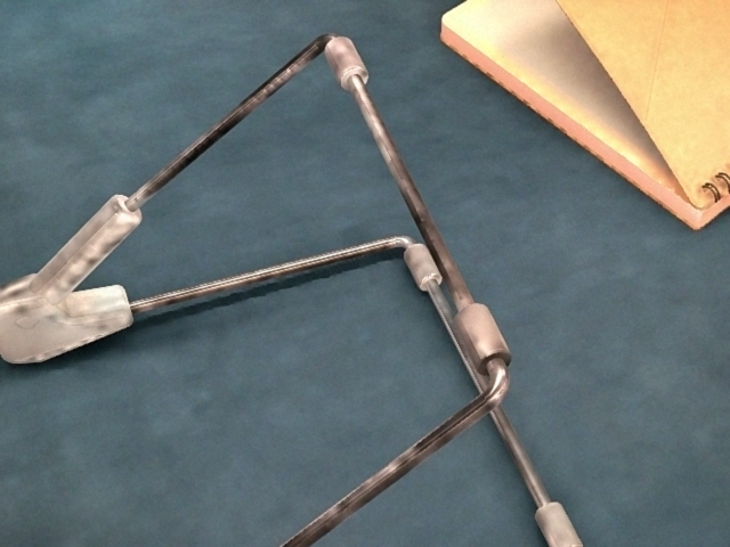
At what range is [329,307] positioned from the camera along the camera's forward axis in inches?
17.94

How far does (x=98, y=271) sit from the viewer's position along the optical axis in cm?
47.0

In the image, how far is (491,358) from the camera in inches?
11.70

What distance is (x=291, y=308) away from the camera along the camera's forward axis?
45.6 centimetres

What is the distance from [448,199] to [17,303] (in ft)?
0.538

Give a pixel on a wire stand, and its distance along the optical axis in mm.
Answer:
[58, 318], 429 mm

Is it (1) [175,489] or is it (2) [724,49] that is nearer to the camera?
(1) [175,489]

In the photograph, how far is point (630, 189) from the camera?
48.9cm

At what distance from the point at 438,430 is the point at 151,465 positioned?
0.146 m

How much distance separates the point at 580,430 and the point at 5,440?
187 millimetres

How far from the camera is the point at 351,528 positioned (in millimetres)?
397

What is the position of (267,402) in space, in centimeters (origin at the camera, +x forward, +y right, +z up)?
(42.9, -3.2, -4.3)

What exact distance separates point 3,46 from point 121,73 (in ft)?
0.187

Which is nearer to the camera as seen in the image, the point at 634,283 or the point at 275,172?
the point at 634,283

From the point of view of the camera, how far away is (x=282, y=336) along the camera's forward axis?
1.468ft

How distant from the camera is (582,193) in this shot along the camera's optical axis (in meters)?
0.489

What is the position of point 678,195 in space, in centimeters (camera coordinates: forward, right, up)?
(47.4, 11.5, 2.9)

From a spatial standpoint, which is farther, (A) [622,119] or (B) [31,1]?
(B) [31,1]
